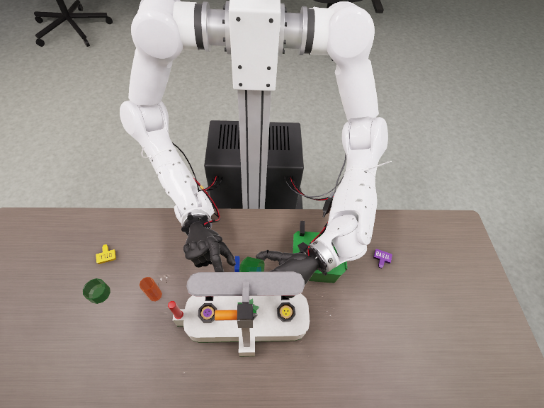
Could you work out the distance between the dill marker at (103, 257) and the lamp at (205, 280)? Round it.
about 48 centimetres
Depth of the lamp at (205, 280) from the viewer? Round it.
about 67 centimetres
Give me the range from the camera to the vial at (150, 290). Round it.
about 86 centimetres
